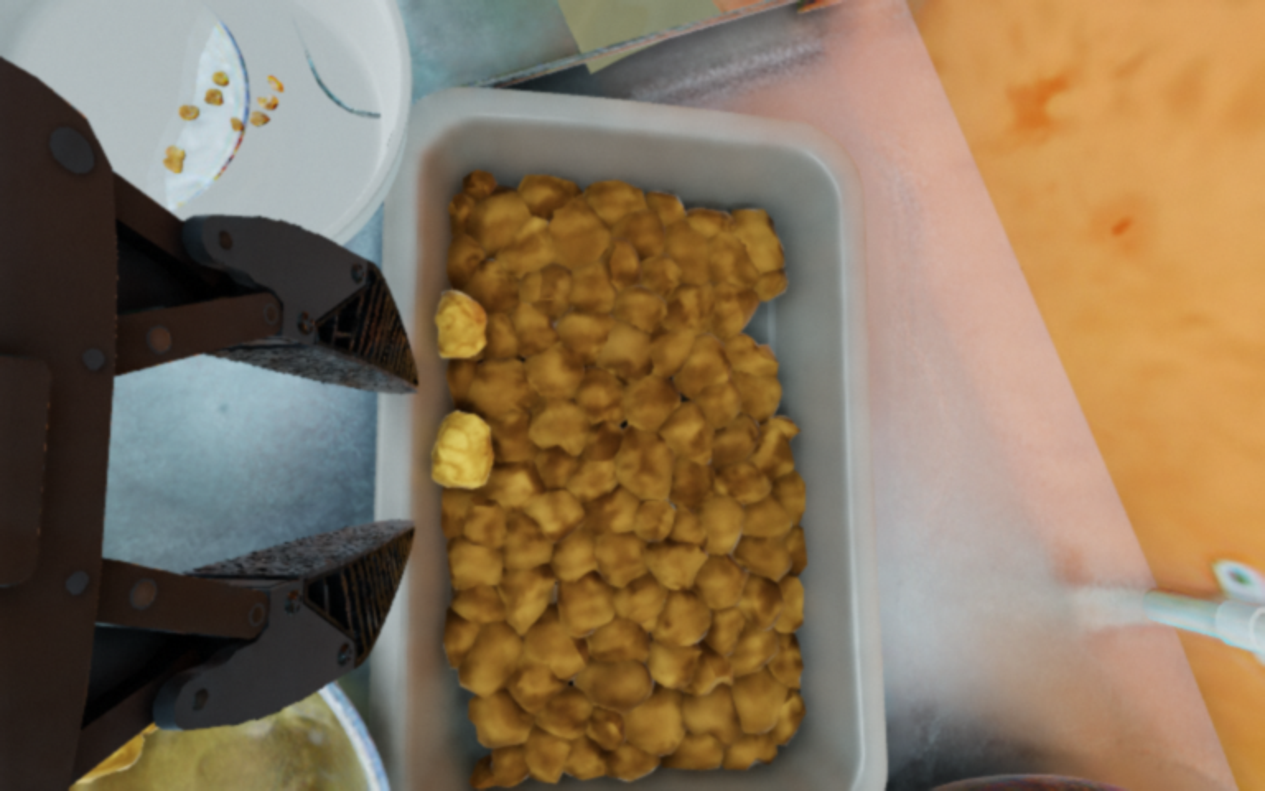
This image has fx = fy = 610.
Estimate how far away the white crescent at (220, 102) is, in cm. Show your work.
Real span ≈ 6.5 cm
Edges: (191, 200), (237, 46)
Apparent span = √((237 - 191)² + (200 - 46)²) = 161 px
Distance = focal length × real span / apparent span = 610 × 6.5 / 161 = 24.6 cm
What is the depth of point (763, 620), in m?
0.27
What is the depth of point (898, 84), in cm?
33.4
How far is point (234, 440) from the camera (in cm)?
26.4
